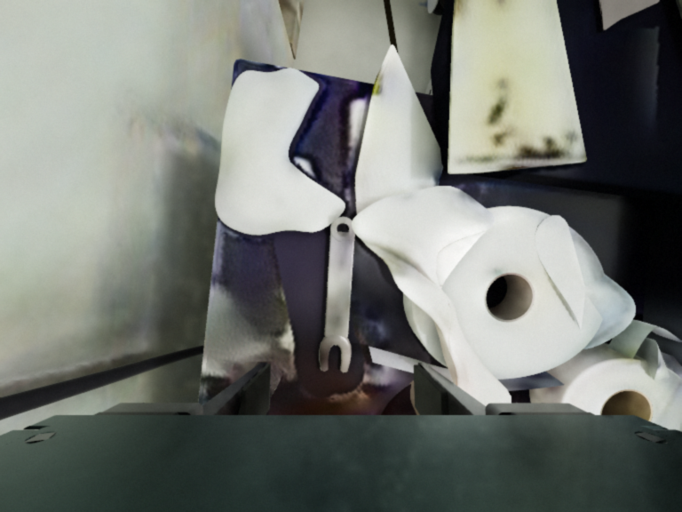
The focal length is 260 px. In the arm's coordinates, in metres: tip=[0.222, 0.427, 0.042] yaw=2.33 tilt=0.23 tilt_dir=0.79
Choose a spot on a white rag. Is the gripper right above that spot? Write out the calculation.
White rag: pixel (246, 182)
Spot straight below the gripper: (341, 337)
Error right in the picture ≈ -0.071 m
Error up in the picture ≈ 0.123 m
Picture right, in the arm's axes = (cos(yaw), sin(yaw)) = (cos(2.33), sin(2.33)) = (-0.688, 0.725)
Picture up, in the arm's axes = (-sin(yaw), cos(yaw)) = (-0.725, -0.688)
Move = error right * picture right + error up * picture up = -0.071 * (-0.688, 0.725) + 0.123 * (-0.725, -0.688) = (-0.040, -0.136) m
New position = tip + move = (0.222, 0.427) + (-0.040, -0.136) = (0.182, 0.291) m
Length of the move = sqrt((-0.040)^2 + (-0.136)^2) = 0.142 m
Lined up (within 0.02 m)? 0.142 >= 0.02, so no
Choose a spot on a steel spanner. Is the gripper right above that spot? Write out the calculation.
Steel spanner: pixel (341, 289)
Spot straight below the gripper: (341, 337)
Error right in the picture ≈ 0.000 m
Error up in the picture ≈ 0.040 m
Picture right, in the arm's axes = (cos(yaw), sin(yaw)) = (cos(2.33), sin(2.33)) = (-0.688, 0.725)
Picture up, in the arm's axes = (-sin(yaw), cos(yaw)) = (-0.725, -0.688)
Move = error right * picture right + error up * picture up = 0.000 * (-0.688, 0.725) + 0.040 * (-0.725, -0.688) = (-0.029, -0.028) m
New position = tip + move = (0.222, 0.427) + (-0.029, -0.028) = (0.193, 0.399) m
Length of the move = sqrt((-0.029)^2 + (-0.028)^2) = 0.040 m
Lined up (within 0.02 m)? 0.040 >= 0.02, so no
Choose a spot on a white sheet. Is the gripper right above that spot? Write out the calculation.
White sheet: pixel (403, 136)
Spot straight below the gripper: (341, 337)
Error right in the picture ≈ 0.047 m
Error up in the picture ≈ 0.160 m
Picture right, in the arm's axes = (cos(yaw), sin(yaw)) = (cos(2.33), sin(2.33)) = (-0.688, 0.725)
Picture up, in the arm's axes = (-sin(yaw), cos(yaw)) = (-0.725, -0.688)
Move = error right * picture right + error up * picture up = 0.047 * (-0.688, 0.725) + 0.160 * (-0.725, -0.688) = (-0.148, -0.076) m
New position = tip + move = (0.222, 0.427) + (-0.148, -0.076) = (0.074, 0.351) m
Length of the move = sqrt((-0.148)^2 + (-0.076)^2) = 0.166 m
Lined up (within 0.02 m)? 0.166 >= 0.02, so no
